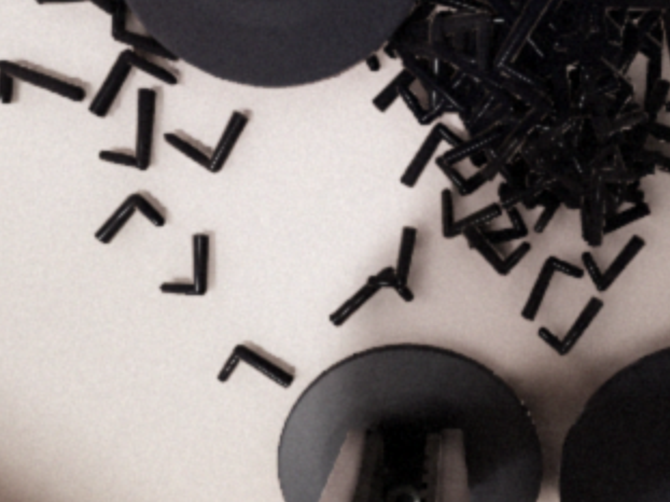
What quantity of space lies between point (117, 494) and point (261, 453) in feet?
0.126

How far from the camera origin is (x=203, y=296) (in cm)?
14.1

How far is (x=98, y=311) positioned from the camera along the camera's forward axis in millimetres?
147

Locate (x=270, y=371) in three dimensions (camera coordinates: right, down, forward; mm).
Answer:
(-13, 28, 137)

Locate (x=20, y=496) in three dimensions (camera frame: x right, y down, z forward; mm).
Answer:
(-74, 61, 162)

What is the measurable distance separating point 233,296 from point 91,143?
4.4 centimetres

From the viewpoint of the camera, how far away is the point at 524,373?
0.416 feet

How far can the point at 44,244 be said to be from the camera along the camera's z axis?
0.147m

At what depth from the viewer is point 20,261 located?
0.149 meters

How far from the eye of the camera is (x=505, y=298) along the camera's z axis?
12.5cm

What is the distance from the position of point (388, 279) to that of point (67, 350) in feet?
0.258

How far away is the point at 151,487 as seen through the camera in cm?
15.4

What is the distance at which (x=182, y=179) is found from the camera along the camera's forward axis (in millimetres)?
136

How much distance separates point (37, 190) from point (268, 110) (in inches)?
2.15

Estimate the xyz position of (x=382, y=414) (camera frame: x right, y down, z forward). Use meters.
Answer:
(0.012, 0.038, 0.132)

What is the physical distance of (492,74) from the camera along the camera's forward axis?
10.7cm
